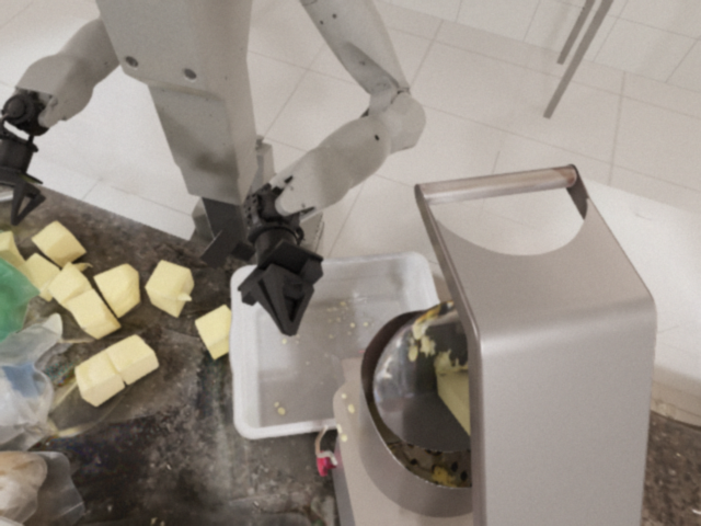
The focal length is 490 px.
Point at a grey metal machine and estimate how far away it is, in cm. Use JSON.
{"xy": [526, 399], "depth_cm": 30.3}
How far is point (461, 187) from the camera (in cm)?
35.2
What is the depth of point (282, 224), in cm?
67.3
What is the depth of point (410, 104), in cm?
97.9
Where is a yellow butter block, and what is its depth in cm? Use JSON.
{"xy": [169, 289], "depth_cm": 105.4}
